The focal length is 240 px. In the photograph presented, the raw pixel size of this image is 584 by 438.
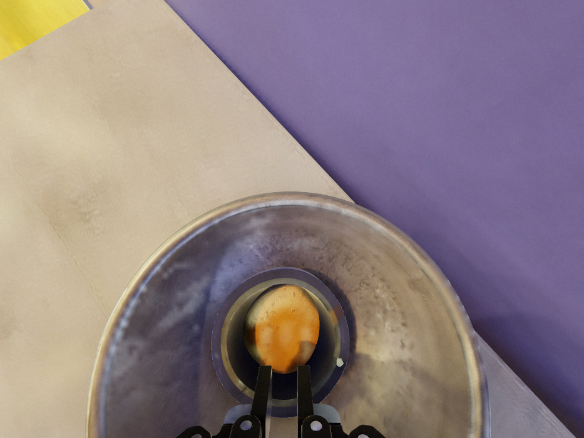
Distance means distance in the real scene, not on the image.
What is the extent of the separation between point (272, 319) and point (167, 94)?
0.788 feet

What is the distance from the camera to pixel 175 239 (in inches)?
5.30

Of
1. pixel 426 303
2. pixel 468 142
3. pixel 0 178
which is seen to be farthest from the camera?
pixel 0 178

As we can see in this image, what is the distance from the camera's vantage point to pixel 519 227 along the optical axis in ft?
0.38

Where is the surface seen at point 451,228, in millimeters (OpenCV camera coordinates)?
(105, 6, 158)

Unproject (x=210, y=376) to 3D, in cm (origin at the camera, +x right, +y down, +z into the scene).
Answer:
(-5.9, 11.5, 17.8)

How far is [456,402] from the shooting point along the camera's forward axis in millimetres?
132

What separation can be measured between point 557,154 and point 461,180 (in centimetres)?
4.1

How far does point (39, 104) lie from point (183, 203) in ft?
0.60

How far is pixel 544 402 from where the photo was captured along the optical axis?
9.28 inches

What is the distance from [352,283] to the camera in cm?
19.0

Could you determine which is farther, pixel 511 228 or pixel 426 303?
pixel 426 303

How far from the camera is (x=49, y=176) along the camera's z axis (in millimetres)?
222

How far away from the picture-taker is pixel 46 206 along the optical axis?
216 mm

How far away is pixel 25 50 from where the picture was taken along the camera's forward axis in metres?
0.25

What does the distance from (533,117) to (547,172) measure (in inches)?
0.94

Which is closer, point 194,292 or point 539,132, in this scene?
point 539,132
